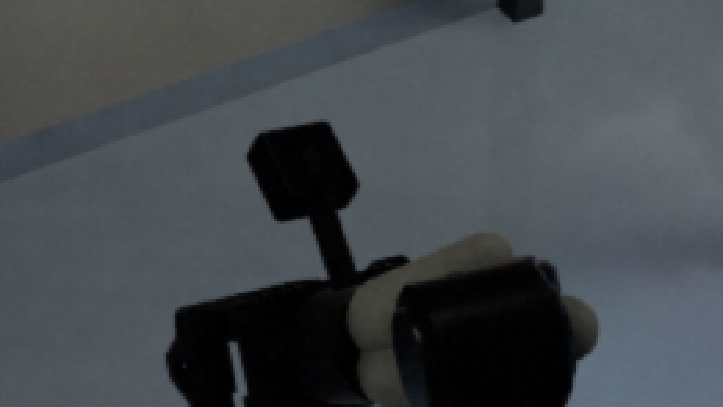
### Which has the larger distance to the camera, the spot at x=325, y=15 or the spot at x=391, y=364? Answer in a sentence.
I'd go with the spot at x=325, y=15.

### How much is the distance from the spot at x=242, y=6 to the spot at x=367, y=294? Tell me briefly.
Close to 1.139m.

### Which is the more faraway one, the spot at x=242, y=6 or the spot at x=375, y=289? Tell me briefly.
The spot at x=242, y=6, I'd say.

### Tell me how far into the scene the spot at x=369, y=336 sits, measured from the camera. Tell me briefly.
Somewhere near 0.776m.

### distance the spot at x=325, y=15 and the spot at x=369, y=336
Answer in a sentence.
I get 1.208m.

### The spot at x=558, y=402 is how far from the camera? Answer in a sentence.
That's 0.696m.

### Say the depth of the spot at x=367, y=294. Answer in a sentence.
I'd estimate 0.779m.

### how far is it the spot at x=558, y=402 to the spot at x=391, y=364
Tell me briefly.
~0.101m

